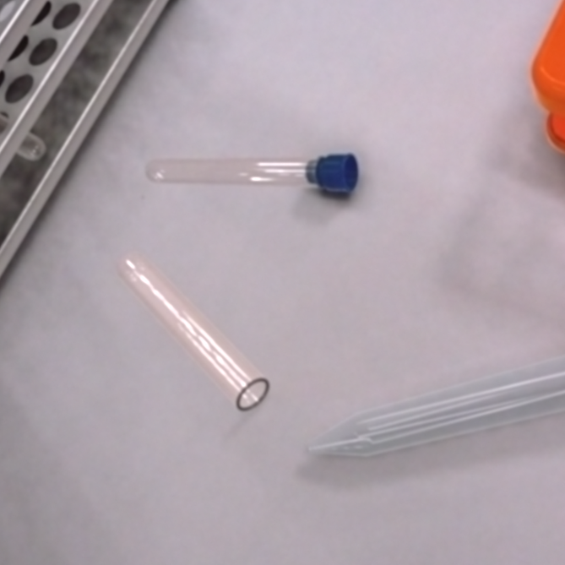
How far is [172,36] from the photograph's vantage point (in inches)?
15.12

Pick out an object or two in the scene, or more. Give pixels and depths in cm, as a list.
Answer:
- blue capped clear tube [243,169]: 30.2 cm
- orange capped translucent tube [412,418]: 22.3 cm
- open clear tube [133,266]: 30.4 cm

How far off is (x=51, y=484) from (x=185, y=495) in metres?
0.07

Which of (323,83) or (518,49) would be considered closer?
(518,49)

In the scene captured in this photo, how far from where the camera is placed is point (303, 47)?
33.6 centimetres

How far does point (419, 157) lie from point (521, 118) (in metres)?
0.04

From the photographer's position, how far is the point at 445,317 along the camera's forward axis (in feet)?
0.82

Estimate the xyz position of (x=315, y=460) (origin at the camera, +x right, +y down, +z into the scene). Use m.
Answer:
(0.012, 0.064, 0.249)

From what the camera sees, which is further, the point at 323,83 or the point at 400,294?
the point at 323,83

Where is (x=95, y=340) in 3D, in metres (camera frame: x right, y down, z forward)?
(-0.084, 0.026, 0.316)

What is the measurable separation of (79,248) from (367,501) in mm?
194

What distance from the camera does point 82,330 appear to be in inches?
12.68

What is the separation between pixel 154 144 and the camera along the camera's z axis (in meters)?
0.35

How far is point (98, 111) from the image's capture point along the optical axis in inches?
14.51

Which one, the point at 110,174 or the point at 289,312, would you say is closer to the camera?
the point at 289,312

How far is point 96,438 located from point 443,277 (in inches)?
6.24

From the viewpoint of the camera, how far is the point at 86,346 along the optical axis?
12.48 inches

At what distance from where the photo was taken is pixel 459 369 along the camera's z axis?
9.42 inches
